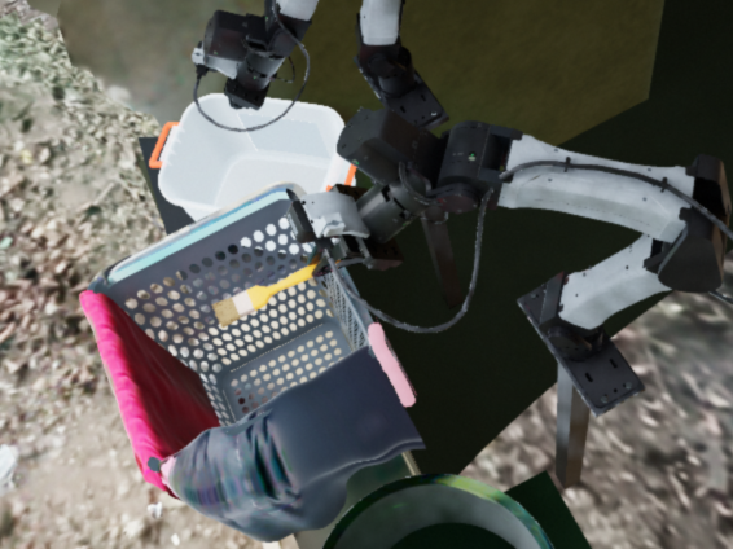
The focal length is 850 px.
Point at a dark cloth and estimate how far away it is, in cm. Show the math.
Location: (281, 487)
Endpoints: (206, 516), (411, 385)
Apparent size = √((411 − 206)² + (516 − 385)²) = 243 px
Physical size ≈ 30.5 cm
Distance = focal length × physical size ÷ apparent size = 850 × 30.5 ÷ 243 = 106.7 cm
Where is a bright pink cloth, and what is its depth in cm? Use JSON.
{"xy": [154, 402], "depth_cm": 117.9}
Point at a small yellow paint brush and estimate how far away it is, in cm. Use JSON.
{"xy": [232, 308], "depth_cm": 101.5}
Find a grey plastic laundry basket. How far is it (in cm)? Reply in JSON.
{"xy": [118, 286], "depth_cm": 123.2}
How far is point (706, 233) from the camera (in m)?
0.801
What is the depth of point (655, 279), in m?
0.924
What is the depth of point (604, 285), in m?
1.003
